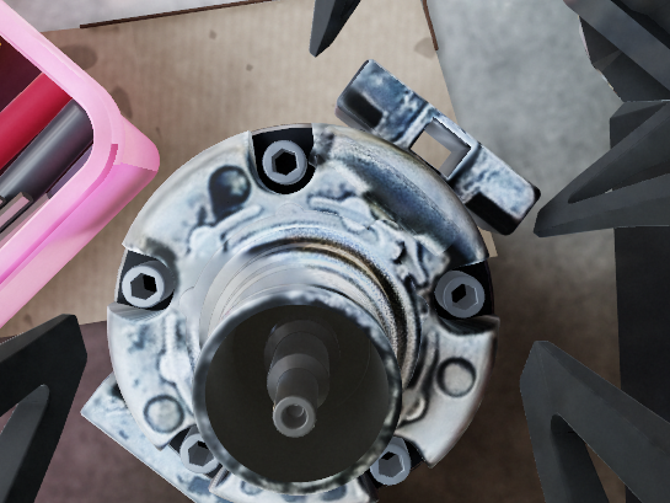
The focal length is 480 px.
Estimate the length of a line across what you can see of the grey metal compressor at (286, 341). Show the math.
Actual span ~ 15.8 cm
Edge pixels: (175, 486), (455, 123)
Span in pixels = sqrt((455 - 175)**2 + (486 - 123)**2) = 458 px
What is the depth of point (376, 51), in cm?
31.1
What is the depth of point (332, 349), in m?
0.113
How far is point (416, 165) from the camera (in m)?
0.138
